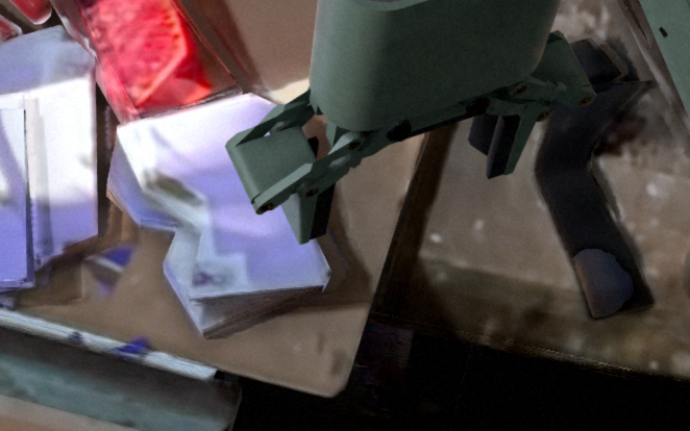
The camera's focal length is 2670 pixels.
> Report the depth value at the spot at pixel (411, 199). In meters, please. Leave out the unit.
1.32
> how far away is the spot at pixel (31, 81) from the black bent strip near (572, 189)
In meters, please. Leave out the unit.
0.27
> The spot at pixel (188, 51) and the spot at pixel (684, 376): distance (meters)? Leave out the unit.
0.29
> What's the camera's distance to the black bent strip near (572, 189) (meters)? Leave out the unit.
1.33
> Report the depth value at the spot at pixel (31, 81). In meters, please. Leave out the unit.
1.30
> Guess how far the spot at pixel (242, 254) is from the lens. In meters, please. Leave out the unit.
1.25
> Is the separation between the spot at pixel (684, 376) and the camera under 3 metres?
yes
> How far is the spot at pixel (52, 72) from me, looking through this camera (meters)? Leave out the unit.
1.30
